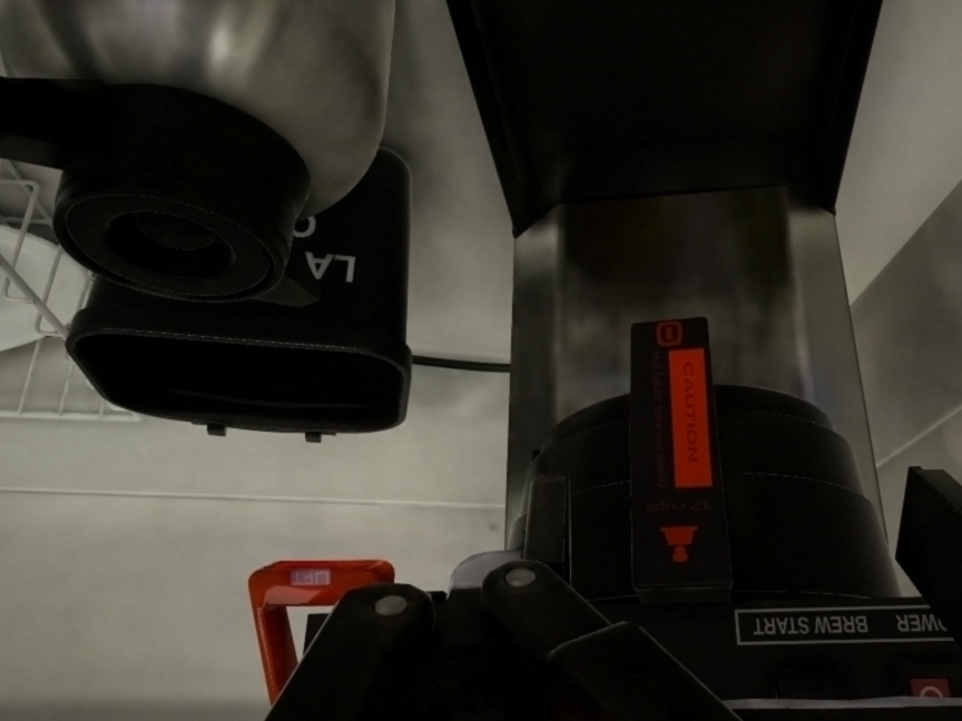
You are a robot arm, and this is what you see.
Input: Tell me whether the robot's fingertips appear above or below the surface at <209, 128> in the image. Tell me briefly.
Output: The robot's fingertips appear below the surface at <209, 128> in the image.
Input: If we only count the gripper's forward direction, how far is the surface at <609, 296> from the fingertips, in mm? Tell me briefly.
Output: Around 328 mm to go.
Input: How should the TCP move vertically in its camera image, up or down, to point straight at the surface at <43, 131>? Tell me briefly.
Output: Up, in the image.
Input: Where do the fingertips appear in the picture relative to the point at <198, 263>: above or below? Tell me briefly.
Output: The fingertips appear below the point at <198, 263> in the picture.
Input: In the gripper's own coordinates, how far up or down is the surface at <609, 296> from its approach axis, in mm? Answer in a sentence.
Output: The TCP, moving up or down in the end effector's frame to center on the surface at <609, 296>, needs to go 31 mm down.
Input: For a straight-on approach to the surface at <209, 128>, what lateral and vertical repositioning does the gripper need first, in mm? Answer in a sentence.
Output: Move the gripper 181 mm to the left and 68 mm up.
